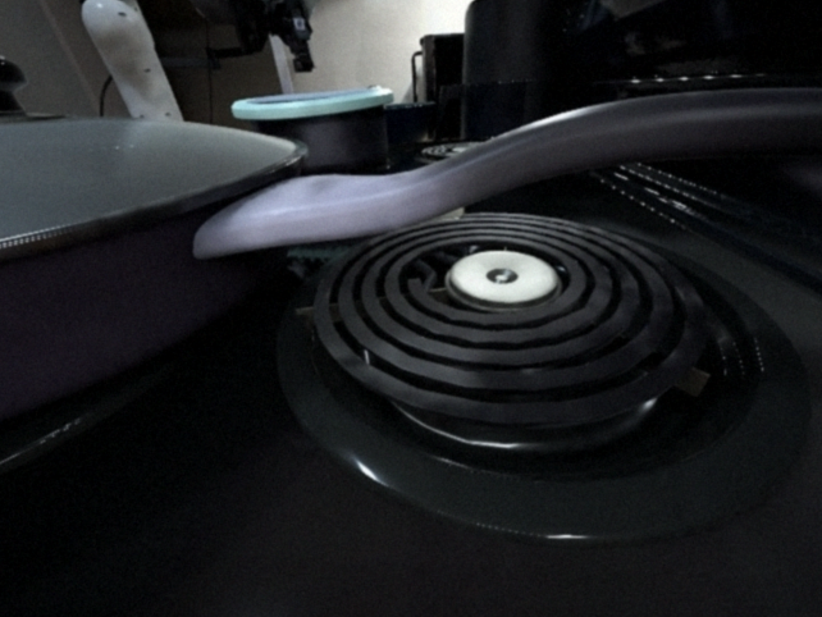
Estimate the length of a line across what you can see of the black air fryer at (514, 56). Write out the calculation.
True span ≈ 18.0 cm
Opposite edges: (462, 65), (547, 51)
Span in pixels = √((547 - 462)² + (65 - 51)²) = 86 px
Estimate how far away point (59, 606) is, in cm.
7.7
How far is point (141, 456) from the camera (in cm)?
10.9
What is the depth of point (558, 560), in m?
0.078
